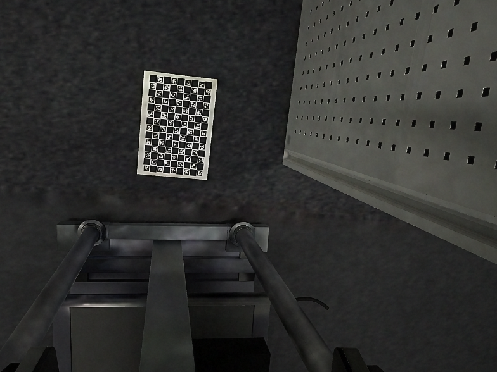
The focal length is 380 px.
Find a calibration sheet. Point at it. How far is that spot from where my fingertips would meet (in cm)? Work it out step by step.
Where the fingertips would meet: at (197, 338), depth: about 13.0 cm
Calibration sheet: at (175, 118), depth: about 109.9 cm
Ahead = object depth - fingertip depth = 109.9 - 13.0 = 96.9 cm
Right of the fingertips: about -10.1 cm
Down from the fingertips: about -25.6 cm
Total distance = sqrt(ahead^2 + right^2 + down^2) = sqrt(96.9^2 + (-10.1)^2 + (-25.6)^2) = 100.7 cm
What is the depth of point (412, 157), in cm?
53.4
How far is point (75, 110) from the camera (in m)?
1.065
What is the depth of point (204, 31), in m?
1.062
